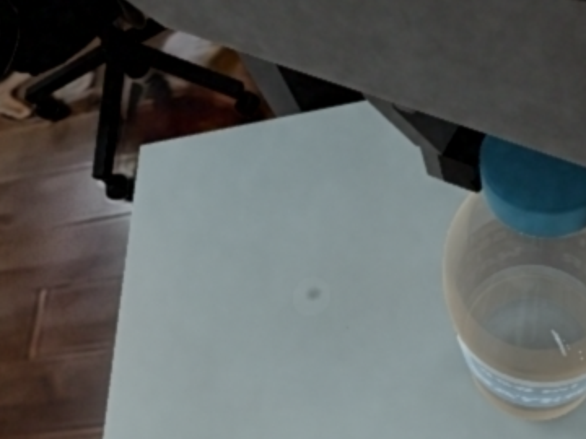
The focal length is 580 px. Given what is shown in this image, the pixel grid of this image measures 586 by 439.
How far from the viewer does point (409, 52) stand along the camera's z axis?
0.308ft

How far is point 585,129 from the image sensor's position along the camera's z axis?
0.277 ft

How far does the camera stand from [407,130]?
0.450 feet

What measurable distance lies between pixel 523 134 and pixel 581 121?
12 mm

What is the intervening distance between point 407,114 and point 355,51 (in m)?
0.034

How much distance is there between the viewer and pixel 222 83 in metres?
1.433

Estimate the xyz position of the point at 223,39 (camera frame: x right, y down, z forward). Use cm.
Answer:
(-1.5, -3.9, 12.9)

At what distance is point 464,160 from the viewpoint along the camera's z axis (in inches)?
5.41

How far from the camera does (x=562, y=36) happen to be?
0.235ft

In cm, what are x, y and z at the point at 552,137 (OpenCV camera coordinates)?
(4.2, -1.3, 9.1)

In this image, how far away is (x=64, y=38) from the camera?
1.157 metres

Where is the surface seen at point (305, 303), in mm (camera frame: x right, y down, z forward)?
(9, 55, 389)

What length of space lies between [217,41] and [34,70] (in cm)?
118.4

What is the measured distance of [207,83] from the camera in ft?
4.727

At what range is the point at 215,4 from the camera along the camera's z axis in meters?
0.117
